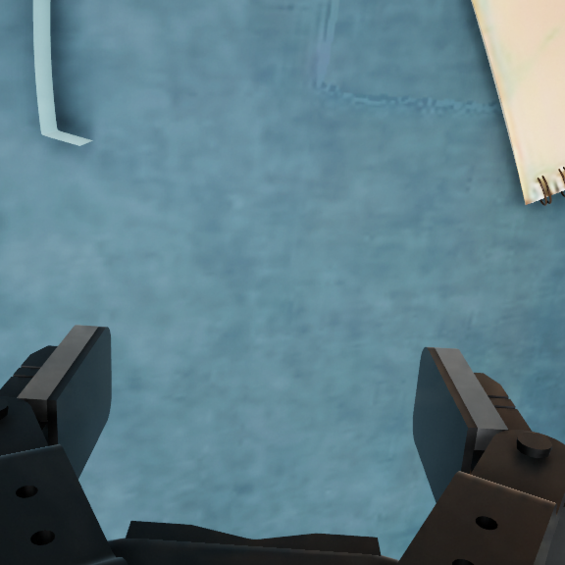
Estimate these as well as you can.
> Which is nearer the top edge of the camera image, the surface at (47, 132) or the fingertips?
the surface at (47, 132)
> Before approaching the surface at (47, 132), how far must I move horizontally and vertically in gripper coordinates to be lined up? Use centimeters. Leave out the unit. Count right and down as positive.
[-8.9, -3.8]
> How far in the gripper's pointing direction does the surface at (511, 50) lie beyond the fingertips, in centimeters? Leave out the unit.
14.5
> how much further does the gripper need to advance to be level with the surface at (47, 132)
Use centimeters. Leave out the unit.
14.2
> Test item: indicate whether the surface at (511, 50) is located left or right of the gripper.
right
